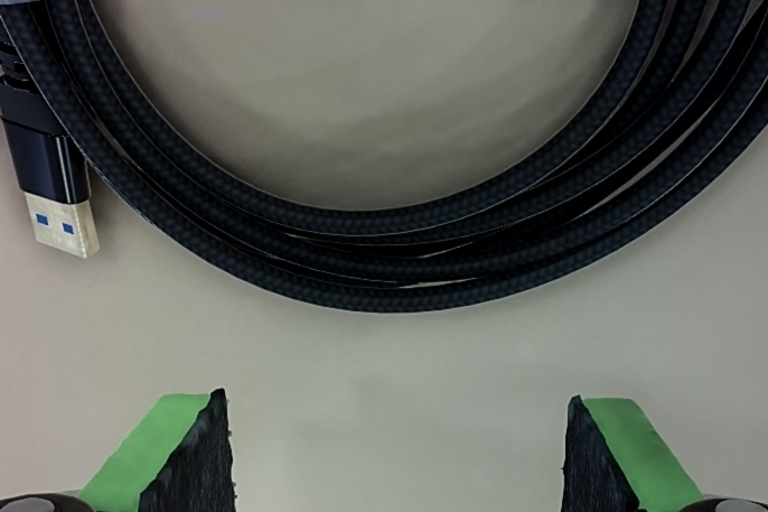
Prompt: Could you tell me the side and height adjustment to line the gripper up with the black coiled usb cable at [518, 253]?
[A] right by 2.0cm, down by 2.2cm [B] left by 2.0cm, down by 2.2cm [C] right by 2.0cm, up by 2.2cm [D] left by 2.0cm, up by 2.2cm
Response: C

Prompt: to reach the spot at pixel [344, 21] do the jaws go right?
[A] Yes [B] No
Response: B

Prompt: Compute the x-y correction (tool frame, no approach) needed to point the gripper at the spot at pixel [251, 199].
[A] right by 2.8cm, down by 3.1cm [B] left by 2.8cm, down by 3.1cm [C] left by 2.8cm, up by 3.1cm [D] right by 2.8cm, up by 3.1cm
Response: C

Prompt: How far forward until the jaws are level with the black coiled usb cable at [518, 253]?
[A] 2.1cm [B] 4.4cm
Response: B

Prompt: Does the spot at pixel [556, 335] lie left or right of the jaws?
[A] left [B] right
Response: B

Prompt: up or down in the picture so the gripper points at the spot at pixel [344, 21]
[A] up [B] down
Response: A

